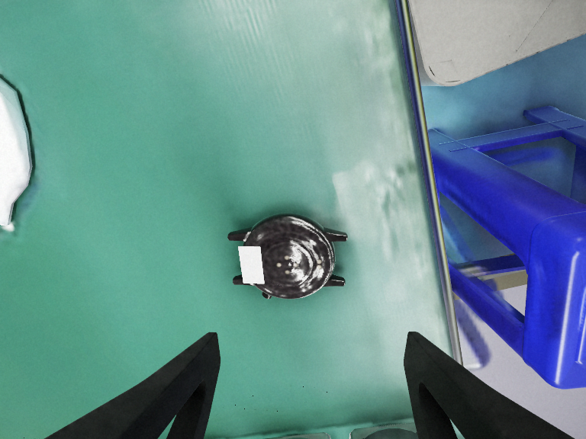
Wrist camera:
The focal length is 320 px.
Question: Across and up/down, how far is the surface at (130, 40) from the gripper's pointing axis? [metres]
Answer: 0.073 m left, then 0.098 m up

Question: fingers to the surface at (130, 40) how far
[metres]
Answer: approximately 0.134 m

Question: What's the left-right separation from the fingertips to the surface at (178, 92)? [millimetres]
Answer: 57 mm left

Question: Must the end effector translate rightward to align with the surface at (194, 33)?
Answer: no

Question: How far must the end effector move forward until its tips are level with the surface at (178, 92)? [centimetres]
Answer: approximately 5.5 cm

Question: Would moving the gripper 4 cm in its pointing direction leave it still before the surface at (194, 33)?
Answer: yes

